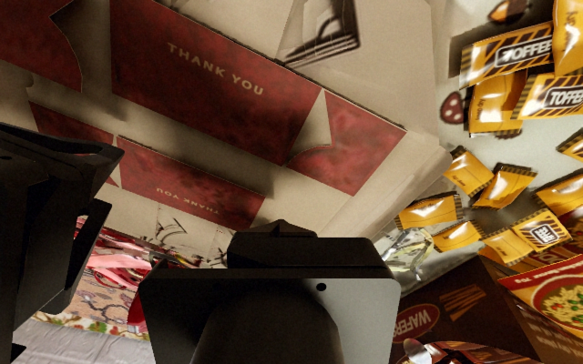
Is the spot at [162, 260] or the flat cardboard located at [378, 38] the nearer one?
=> the spot at [162, 260]
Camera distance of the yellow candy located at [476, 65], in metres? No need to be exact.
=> 0.14 metres
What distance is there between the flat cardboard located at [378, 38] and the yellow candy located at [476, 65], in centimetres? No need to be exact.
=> 6 centimetres
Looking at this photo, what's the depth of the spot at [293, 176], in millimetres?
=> 204 millimetres
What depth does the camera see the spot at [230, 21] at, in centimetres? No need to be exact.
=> 14 centimetres
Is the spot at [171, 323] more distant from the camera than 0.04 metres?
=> yes
